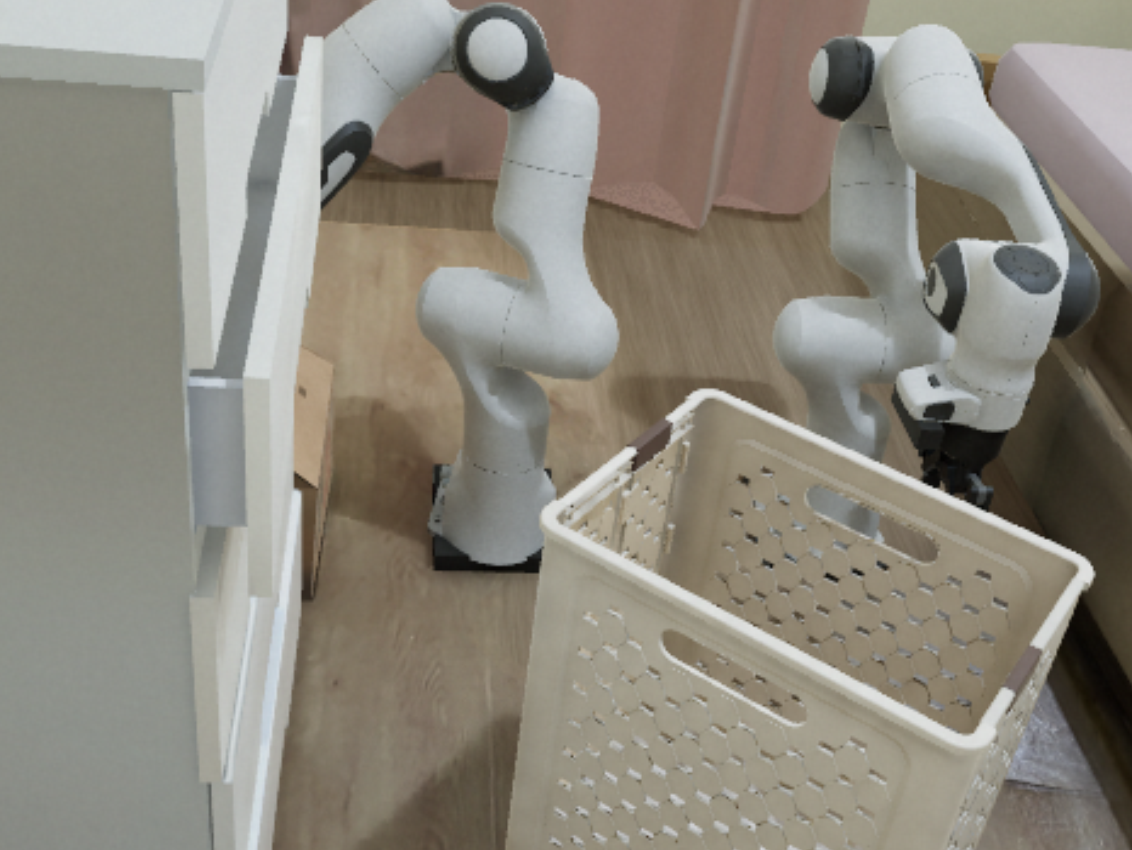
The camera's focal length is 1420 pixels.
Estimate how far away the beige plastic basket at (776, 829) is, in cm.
126.4
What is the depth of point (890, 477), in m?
1.318
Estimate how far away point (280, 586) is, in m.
1.521
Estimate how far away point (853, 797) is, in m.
1.135
